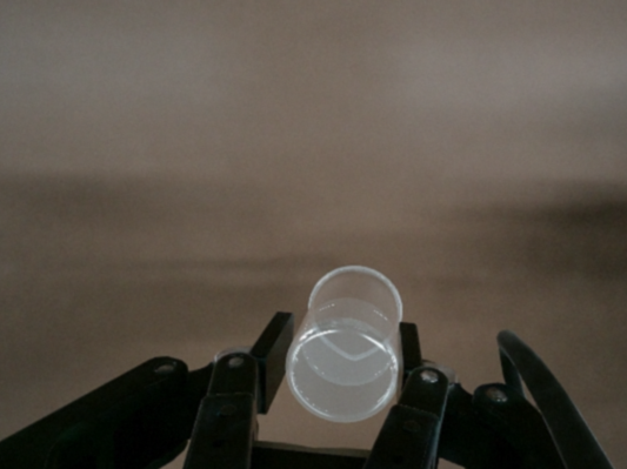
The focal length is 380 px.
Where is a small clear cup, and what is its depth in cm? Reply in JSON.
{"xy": [338, 354], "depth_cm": 13.9}
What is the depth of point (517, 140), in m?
0.239
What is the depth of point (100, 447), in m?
0.089
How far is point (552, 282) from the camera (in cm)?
26.7
